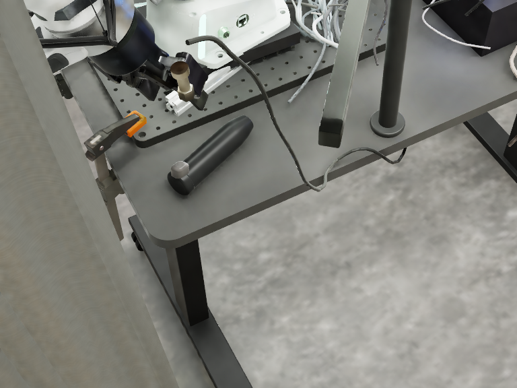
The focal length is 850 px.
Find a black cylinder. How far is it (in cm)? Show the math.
Pixel: (177, 178)
Endpoints: (172, 187), (247, 117)
Span in pixels = sqrt((247 - 172)**2 + (187 - 117)**2) = 103 px
True span ~ 15.2 cm
Distance = focal length * true span / span in pixels = 850 * 15.2 / 103 = 125.4 cm
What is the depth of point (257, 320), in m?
2.020
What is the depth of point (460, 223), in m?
2.185
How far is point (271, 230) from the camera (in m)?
2.180
